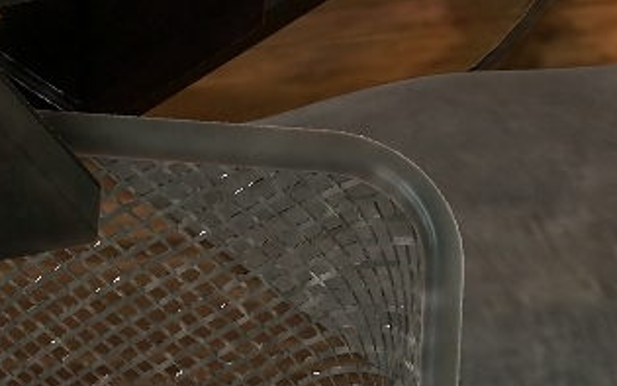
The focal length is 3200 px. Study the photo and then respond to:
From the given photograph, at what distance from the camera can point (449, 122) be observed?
3.739ft

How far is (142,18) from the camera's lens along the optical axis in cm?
142.7

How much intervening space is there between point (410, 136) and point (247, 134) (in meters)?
0.756

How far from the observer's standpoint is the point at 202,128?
378 millimetres

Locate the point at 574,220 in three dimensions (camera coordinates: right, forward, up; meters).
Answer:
(0.089, 1.065, -0.009)

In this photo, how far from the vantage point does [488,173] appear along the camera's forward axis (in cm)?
109.7

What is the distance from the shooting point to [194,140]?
37.7cm

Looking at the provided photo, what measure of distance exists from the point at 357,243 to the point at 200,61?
1113 mm

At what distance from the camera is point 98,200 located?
367 millimetres

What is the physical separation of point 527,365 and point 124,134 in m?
0.640

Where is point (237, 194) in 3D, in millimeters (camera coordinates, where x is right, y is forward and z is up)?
(-9, 387, 0)

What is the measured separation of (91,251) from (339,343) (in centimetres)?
9.2

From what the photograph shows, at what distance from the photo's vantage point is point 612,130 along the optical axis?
112.8cm

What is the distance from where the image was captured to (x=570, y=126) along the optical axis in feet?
3.710

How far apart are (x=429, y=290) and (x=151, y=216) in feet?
0.136

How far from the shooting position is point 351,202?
0.386 meters

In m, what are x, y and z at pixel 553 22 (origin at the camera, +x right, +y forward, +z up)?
(0.130, 1.701, 0.091)
